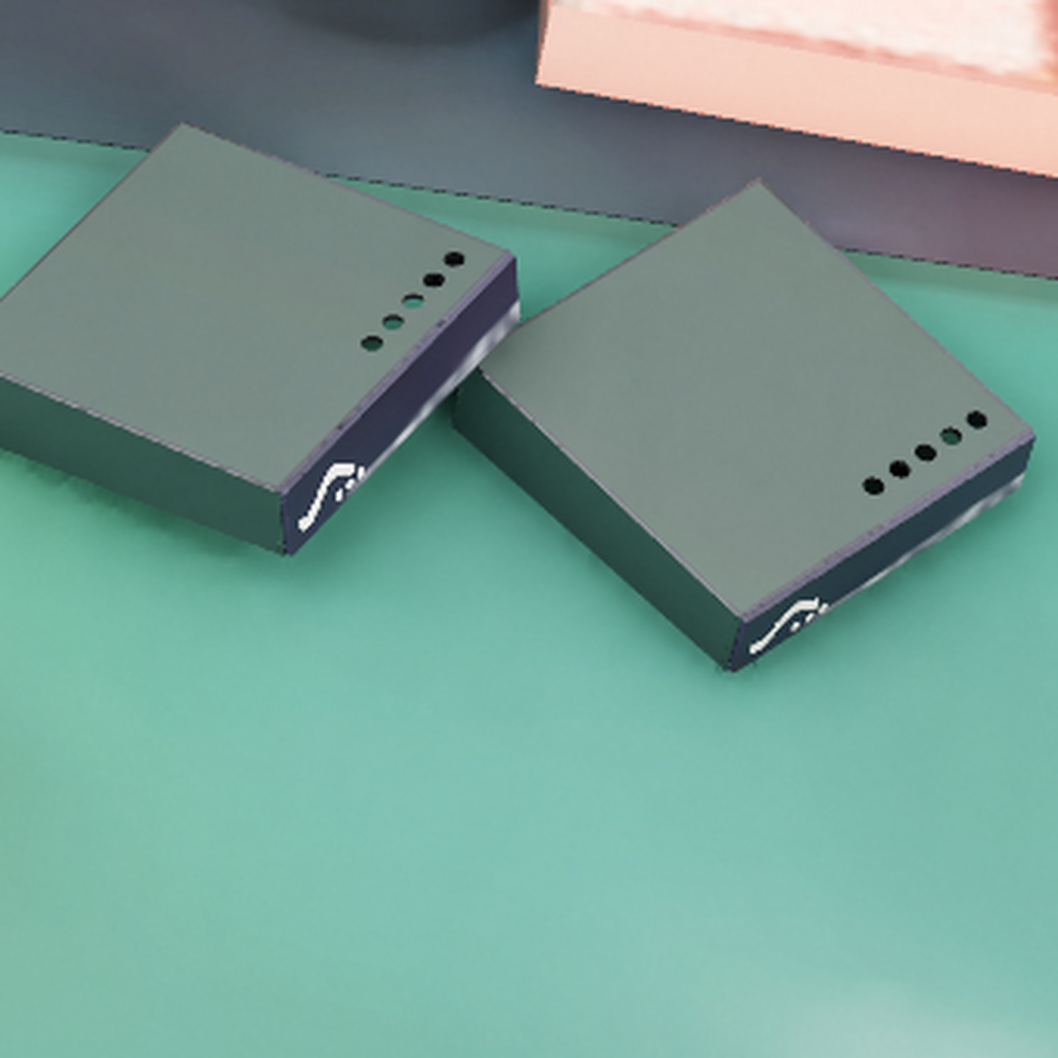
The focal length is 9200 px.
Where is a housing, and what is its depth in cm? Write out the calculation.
Position in the image: (206, 331)
Opposite edges: (37, 262), (425, 418)
Size in the image = sqrt((425 - 37)^2 + (418 - 262)^2) = 418 px
Real size ≈ 11.2 cm
Depth = focal length * real size / size in the image = 9200 * 11.2 / 418 = 246.5 cm
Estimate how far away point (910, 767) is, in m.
2.362
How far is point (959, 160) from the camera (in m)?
2.501
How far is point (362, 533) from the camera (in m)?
2.398
